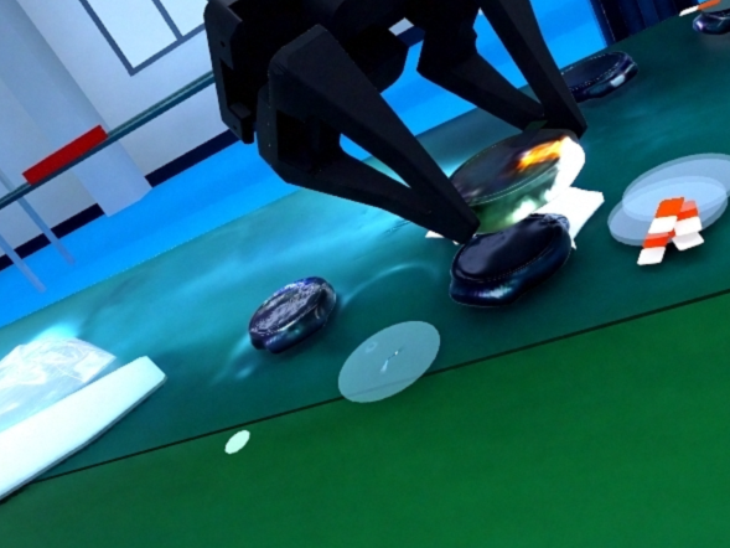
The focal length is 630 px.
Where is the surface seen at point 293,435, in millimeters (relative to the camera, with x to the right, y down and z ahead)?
(-28, 61, 240)

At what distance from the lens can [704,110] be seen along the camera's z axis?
0.28 m

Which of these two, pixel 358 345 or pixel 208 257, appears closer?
pixel 358 345

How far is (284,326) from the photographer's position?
11.37 inches

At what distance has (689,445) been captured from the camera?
0.16 meters

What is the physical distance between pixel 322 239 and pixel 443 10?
0.620 feet

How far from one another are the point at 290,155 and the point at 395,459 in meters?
0.11

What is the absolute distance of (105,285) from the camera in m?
0.59

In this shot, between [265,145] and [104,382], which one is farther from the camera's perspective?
[104,382]

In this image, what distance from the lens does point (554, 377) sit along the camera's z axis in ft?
0.64

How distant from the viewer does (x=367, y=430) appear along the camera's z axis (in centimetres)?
22.0

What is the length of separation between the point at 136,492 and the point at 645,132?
276 millimetres

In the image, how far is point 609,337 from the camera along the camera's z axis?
7.82 inches

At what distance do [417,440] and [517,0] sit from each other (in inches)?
5.81

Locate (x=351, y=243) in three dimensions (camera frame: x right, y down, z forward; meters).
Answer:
(-0.008, -0.018, 0.363)

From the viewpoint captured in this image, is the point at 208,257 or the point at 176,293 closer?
the point at 176,293

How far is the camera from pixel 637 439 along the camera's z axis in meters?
0.16
